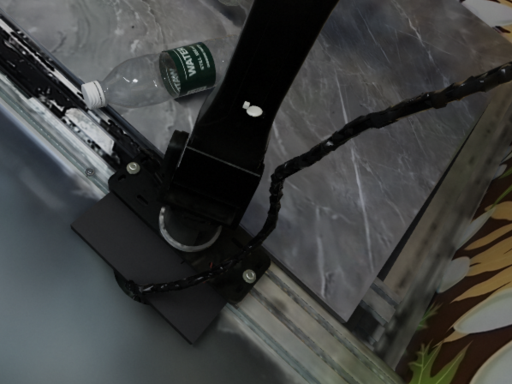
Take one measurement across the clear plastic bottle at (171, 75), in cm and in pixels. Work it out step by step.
Physical span ≈ 6.0 cm
Edges: (165, 50), (177, 97)
Span in pixels = sqrt((177 - 165)^2 + (97 - 50)^2) = 49 px
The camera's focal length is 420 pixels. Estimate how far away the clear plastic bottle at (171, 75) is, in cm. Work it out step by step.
Depth = focal length * physical span / span in pixels = 420 * 6.0 / 49 = 51.4 cm
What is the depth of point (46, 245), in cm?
44.2
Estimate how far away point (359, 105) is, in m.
0.645
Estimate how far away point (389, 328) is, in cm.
55.4
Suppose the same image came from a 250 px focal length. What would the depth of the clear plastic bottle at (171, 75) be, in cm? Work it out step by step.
Depth = focal length * physical span / span in pixels = 250 * 6.0 / 49 = 30.6 cm
